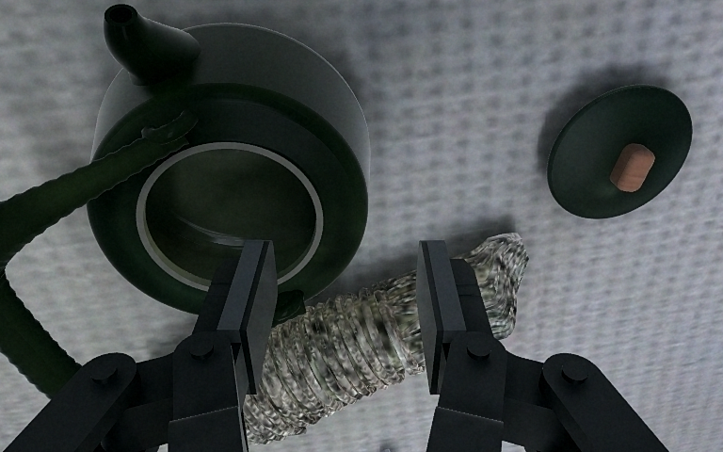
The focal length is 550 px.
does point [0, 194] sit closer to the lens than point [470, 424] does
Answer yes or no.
no
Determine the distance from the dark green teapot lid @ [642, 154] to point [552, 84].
44 millimetres
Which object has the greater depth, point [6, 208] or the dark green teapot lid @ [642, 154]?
the dark green teapot lid @ [642, 154]
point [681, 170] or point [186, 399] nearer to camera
point [186, 399]
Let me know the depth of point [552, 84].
221 millimetres
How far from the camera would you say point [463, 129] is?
227 millimetres
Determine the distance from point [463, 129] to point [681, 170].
109 millimetres
